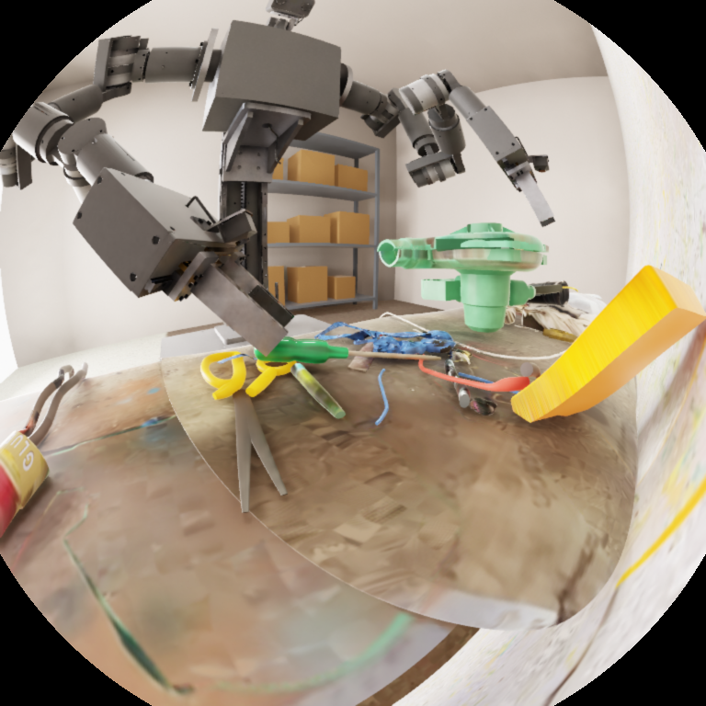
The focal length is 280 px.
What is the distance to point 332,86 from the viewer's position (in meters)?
0.44

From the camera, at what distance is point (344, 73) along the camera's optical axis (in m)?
0.46

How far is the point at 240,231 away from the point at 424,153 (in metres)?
0.67

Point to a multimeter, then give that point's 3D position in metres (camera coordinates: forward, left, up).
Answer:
(565, 384), at (0.106, -0.101, -0.015)

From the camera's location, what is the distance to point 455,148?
0.47m

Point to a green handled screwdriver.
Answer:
[299, 351]

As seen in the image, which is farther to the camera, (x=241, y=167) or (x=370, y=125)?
(x=370, y=125)

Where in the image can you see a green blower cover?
(468, 236)

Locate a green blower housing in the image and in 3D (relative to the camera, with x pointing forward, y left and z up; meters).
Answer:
[493, 279], at (0.297, -0.167, 0.087)

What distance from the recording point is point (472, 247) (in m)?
0.26

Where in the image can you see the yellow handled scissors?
[244,430]

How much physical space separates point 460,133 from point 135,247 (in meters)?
0.61

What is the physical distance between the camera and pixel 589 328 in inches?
3.57

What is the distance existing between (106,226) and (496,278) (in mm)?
371

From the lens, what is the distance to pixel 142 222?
11.4 cm

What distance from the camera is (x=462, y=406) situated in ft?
0.57

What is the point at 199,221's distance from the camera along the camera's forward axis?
0.18 metres

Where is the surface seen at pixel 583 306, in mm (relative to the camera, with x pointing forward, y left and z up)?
(397, -434, 87)

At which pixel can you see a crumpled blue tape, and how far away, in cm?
[437,341], 26.8 cm

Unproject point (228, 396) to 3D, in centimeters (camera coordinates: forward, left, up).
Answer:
(18.3, 8.8, -3.1)

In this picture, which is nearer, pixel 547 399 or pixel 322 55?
pixel 547 399

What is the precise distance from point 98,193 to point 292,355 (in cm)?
19.2

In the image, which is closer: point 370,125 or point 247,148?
point 247,148
